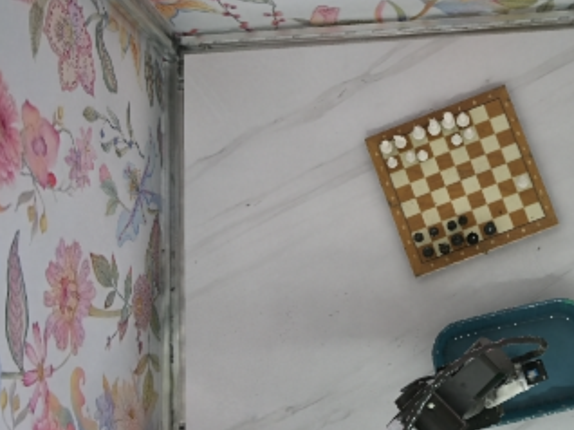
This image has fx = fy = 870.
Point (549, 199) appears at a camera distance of 1.33 meters.
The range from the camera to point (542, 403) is 1.28 meters.
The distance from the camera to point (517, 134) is 1.36 meters.
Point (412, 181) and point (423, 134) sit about 0.08 meters from each other.
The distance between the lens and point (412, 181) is 1.38 meters.
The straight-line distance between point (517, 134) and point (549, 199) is 0.12 meters.
